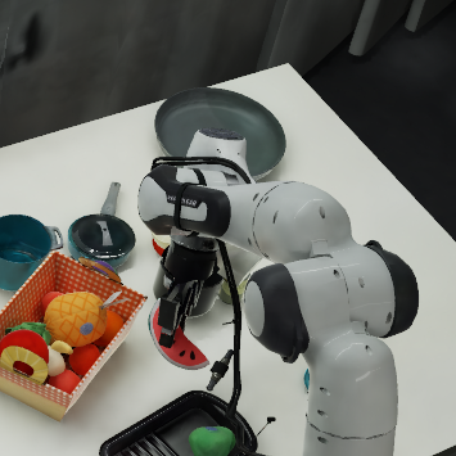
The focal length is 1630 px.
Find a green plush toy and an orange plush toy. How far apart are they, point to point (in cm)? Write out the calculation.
Green plush toy: pixel (208, 451), depth ≈ 254.2 cm
Orange plush toy: pixel (78, 316), depth ≈ 258.5 cm
Gap across the image ≈ 29.4 cm
Depth gap = 258.5 − 254.2 = 4.3 cm
Distance = √(gap across the image² + depth gap²) = √(29.4² + 4.3²) = 29.7 cm
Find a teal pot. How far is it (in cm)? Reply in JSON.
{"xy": [18, 240], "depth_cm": 280.3}
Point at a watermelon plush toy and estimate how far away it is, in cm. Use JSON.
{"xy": [193, 359], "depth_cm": 255.3}
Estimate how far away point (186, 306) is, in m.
2.514
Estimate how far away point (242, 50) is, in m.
4.194
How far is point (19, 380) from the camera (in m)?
2.537
